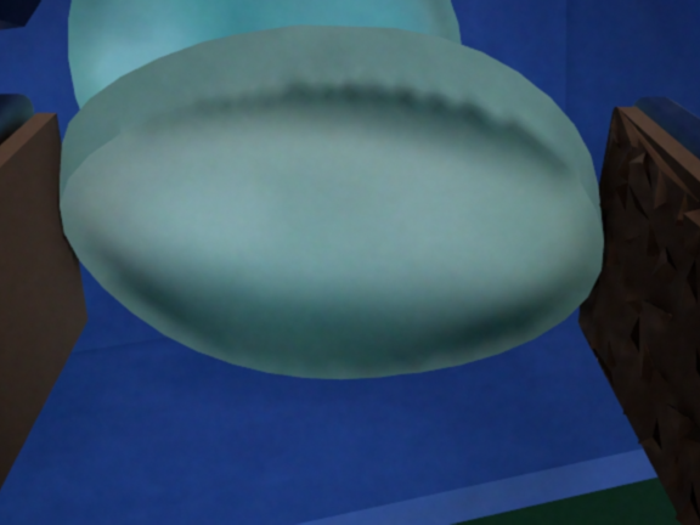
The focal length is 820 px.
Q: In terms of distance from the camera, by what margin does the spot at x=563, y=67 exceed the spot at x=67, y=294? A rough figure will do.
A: 0.05 m
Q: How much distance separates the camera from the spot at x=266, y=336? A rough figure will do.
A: 0.09 m
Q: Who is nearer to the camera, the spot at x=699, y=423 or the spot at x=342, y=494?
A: The spot at x=699, y=423
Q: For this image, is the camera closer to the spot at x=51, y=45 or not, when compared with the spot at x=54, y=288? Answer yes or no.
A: No
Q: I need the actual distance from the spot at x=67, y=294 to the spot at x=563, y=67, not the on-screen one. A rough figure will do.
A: 0.09 m
